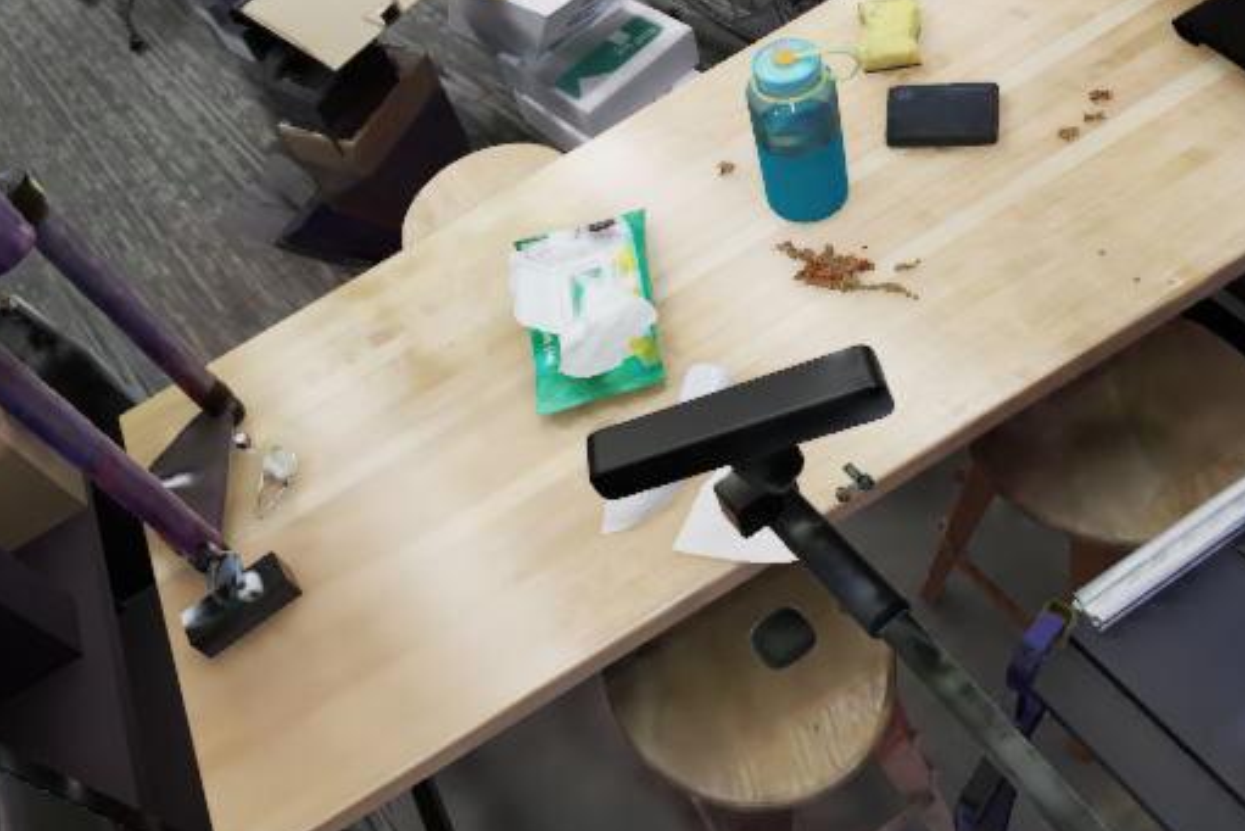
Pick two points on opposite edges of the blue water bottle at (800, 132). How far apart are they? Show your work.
Actual span ≈ 9.6 cm
Edges: (753, 128), (842, 137)
Apparent span = √((842 − 753)² + (137 − 128)²) = 89 px
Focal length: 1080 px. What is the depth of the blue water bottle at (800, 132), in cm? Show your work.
Distance = focal length × actual span / apparent span = 1080 × 9.6 / 89 = 116.5 cm
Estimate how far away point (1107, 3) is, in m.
1.28
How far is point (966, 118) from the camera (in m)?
1.22
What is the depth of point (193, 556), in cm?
116.1
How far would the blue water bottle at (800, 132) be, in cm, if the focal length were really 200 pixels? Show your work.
Distance = focal length × actual span / apparent span = 200 × 9.6 / 89 = 21.6 cm
